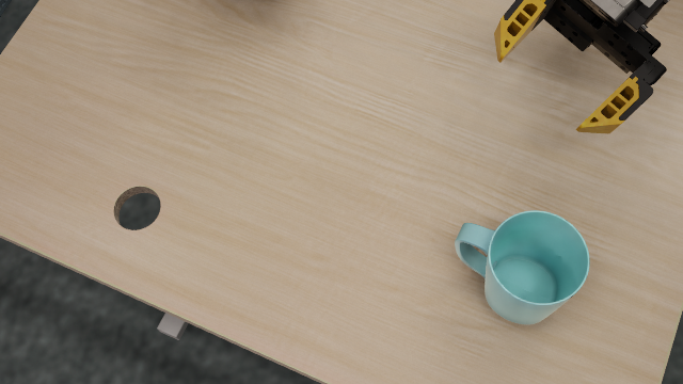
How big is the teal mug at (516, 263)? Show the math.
Actual size ≈ 9.7 cm
Edge pixels: (484, 283), (574, 227)
Size in the image = √((574 − 484)² + (283 − 227)²) = 106 px
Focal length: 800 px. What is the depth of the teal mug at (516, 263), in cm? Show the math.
Distance from the camera = focal length × actual size ÷ size in the image = 800 × 9.7 ÷ 106 = 73.2 cm
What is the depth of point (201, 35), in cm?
93.7
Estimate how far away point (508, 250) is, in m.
0.79
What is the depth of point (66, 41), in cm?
94.3
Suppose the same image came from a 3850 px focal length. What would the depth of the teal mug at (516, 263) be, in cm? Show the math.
Distance from the camera = focal length × actual size ÷ size in the image = 3850 × 9.7 ÷ 106 = 352.3 cm
